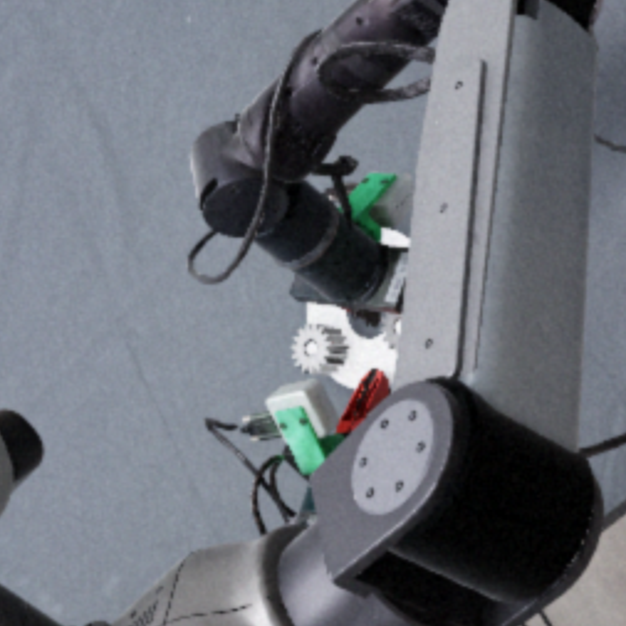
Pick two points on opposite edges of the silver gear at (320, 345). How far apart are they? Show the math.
True size ~ 4.1 cm
Edges: (320, 324), (320, 373)
Size in pixels = 373 - 324 = 49 px
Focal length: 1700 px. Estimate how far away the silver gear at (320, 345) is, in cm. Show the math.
Depth = focal length * true size / size in pixels = 1700 * 4.1 / 49 = 142.2 cm
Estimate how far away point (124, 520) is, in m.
1.565
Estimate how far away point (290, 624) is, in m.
0.844
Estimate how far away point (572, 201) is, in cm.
93.4
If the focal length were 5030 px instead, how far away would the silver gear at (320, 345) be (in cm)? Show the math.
Depth = focal length * true size / size in pixels = 5030 * 4.1 / 49 = 420.9 cm
